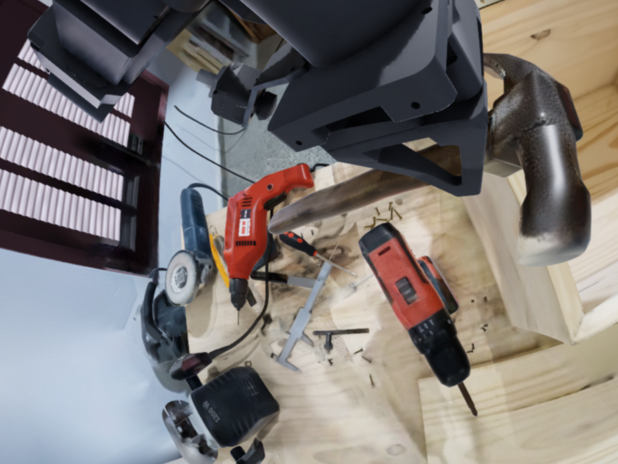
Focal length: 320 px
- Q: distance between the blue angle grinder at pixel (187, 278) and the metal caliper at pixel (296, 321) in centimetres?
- 24.7 cm
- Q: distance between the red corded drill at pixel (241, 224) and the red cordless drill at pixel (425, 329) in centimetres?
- 46.4 cm
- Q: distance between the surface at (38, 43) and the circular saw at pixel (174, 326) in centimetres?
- 89.6 cm
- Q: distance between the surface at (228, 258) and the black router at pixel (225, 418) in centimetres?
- 33.1 cm
